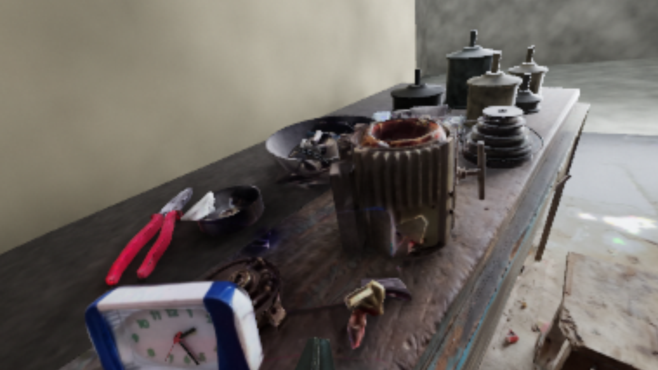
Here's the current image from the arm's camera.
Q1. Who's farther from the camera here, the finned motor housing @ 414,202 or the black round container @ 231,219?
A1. The black round container

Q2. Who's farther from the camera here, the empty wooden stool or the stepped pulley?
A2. The empty wooden stool

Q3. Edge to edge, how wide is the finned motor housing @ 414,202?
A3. About 135 millimetres

